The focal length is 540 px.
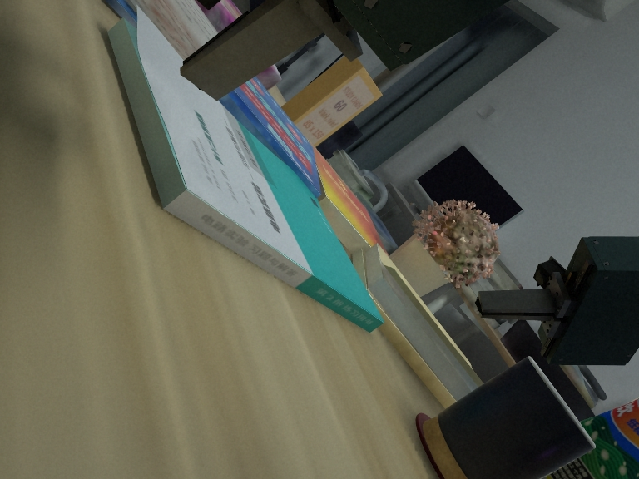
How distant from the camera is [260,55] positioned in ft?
0.79

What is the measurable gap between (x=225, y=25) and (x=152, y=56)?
1.306ft

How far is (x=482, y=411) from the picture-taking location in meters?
0.40

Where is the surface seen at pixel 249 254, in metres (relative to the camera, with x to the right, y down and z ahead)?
(-0.045, 0.009, 0.342)

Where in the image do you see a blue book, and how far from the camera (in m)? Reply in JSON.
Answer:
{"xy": [269, 125], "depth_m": 0.575}

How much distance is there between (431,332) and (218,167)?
32.7cm

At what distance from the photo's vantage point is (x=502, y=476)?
386 millimetres

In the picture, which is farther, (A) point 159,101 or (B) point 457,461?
(B) point 457,461

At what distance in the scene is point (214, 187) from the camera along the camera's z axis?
320 mm

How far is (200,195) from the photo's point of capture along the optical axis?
11.49 inches

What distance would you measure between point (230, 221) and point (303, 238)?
0.400 ft

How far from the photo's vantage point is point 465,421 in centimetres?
40.3

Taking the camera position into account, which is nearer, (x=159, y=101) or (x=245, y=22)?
(x=245, y=22)

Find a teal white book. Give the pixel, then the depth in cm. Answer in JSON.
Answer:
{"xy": [285, 219], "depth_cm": 41.8}

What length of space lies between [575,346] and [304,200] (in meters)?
0.32

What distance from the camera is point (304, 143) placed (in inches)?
28.33

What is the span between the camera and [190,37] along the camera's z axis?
21.85 inches

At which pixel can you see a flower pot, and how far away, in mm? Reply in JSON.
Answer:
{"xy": [442, 255], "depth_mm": 709}

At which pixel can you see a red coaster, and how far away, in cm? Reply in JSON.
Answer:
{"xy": [419, 425], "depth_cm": 42.8}

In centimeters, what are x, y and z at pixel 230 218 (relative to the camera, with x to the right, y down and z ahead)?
(-5.2, -1.2, 31.1)

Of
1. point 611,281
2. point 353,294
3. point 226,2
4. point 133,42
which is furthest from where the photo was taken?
point 226,2

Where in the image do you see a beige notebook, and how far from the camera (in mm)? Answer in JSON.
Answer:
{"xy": [418, 333], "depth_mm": 541}

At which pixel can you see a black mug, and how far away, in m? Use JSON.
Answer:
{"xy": [542, 438], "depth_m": 0.376}
